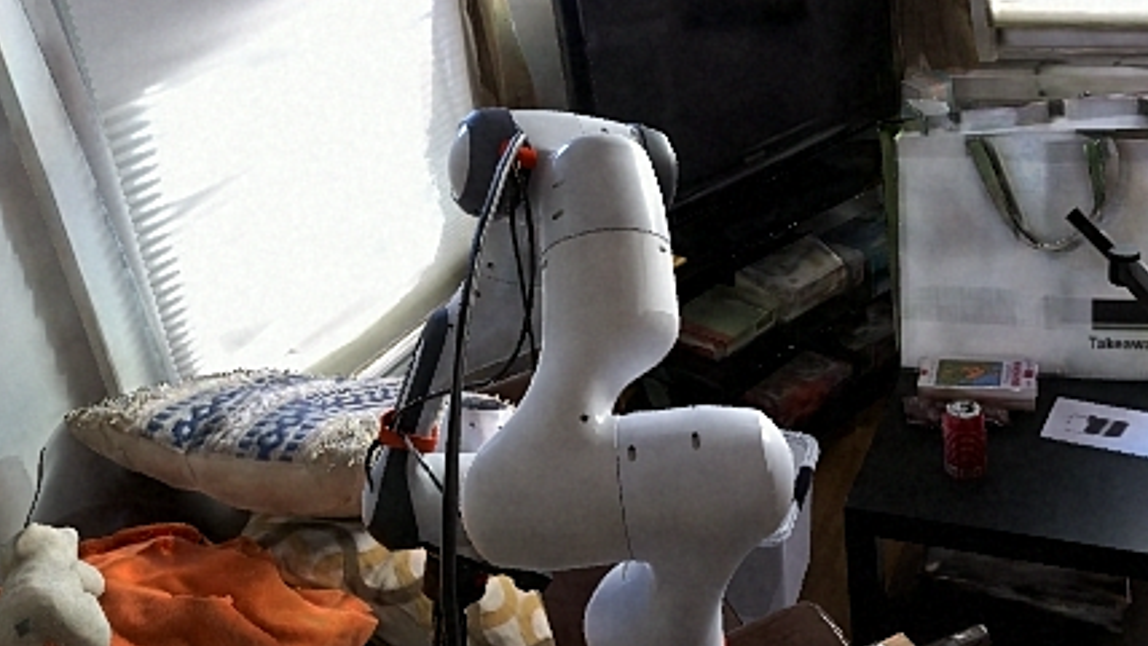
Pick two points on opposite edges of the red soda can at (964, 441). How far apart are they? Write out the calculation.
True size ≈ 13.5 cm
Opposite edges: (964, 399), (964, 482)
Size in the image = 482 - 399 = 83 px
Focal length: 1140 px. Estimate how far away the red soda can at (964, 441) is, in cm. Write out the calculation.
Distance = focal length · true size / size in the image = 1140 · 13.5 / 83 = 185.4 cm
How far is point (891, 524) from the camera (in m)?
1.832
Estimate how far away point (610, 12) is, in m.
2.427
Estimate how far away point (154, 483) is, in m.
1.522
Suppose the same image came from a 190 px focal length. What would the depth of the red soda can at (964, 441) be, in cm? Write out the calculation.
Distance = focal length · true size / size in the image = 190 · 13.5 / 83 = 30.9 cm
